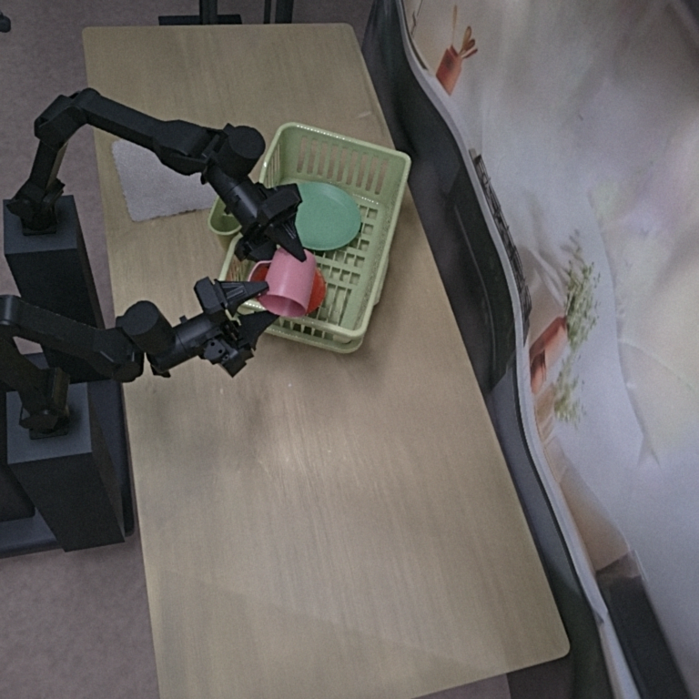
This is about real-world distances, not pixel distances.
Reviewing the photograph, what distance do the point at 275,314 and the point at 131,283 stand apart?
0.46 m

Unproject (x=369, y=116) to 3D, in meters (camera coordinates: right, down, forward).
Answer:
(0.050, -0.564, 1.891)

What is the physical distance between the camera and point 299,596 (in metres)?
1.32

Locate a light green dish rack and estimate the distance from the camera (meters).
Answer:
(358,291), 1.576 meters

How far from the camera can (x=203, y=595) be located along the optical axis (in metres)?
1.30

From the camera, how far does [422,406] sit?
1531 millimetres

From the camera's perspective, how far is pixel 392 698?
1.26 meters

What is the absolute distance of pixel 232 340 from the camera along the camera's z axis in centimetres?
125.5

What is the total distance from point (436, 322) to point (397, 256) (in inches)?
7.09

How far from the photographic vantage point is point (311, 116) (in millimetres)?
1863

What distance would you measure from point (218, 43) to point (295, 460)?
1110mm

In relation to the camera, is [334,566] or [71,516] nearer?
[334,566]

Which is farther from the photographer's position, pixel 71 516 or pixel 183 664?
pixel 71 516

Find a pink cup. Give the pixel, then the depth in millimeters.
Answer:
(286, 295), 1171 millimeters

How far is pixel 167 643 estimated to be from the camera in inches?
49.30

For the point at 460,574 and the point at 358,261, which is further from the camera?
the point at 358,261

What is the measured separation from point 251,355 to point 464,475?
0.49m

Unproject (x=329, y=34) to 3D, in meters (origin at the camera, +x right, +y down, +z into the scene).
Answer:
(-0.051, -0.814, 2.013)

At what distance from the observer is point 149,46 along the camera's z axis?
6.226ft
